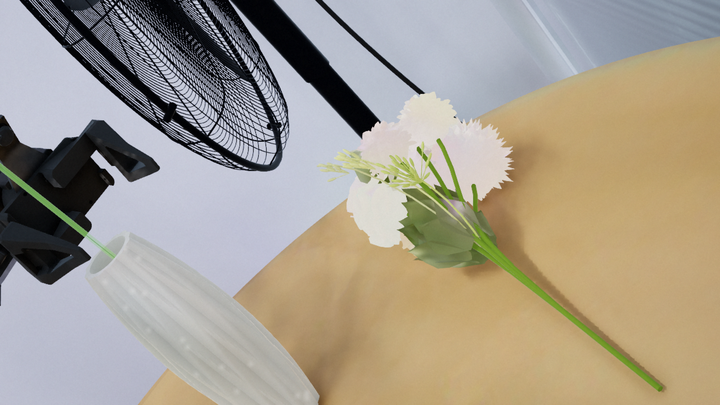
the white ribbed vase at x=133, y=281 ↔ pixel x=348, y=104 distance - 844 mm
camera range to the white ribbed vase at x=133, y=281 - 643 mm
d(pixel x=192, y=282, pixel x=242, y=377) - 84 mm
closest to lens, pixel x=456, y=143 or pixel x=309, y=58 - pixel x=456, y=143
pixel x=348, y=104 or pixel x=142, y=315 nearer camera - pixel x=142, y=315
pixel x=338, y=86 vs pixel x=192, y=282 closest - pixel x=192, y=282
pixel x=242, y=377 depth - 687 mm
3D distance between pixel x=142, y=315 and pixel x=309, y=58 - 813 mm
